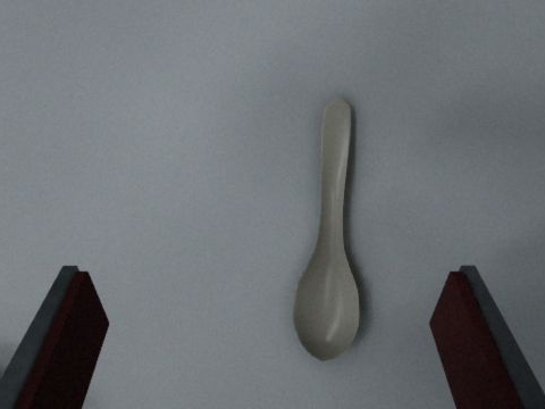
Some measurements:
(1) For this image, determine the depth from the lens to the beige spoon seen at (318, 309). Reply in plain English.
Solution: About 24.8 centimeters.
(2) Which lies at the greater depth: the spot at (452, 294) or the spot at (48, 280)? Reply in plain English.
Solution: Looks like the spot at (48, 280).
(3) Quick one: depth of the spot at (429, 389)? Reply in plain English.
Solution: Roughly 24.9 centimeters.
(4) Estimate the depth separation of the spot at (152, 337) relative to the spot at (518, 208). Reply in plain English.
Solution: The gap is 8.0 centimeters.
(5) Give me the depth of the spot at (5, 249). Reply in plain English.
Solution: 30.7 centimeters, roughly.
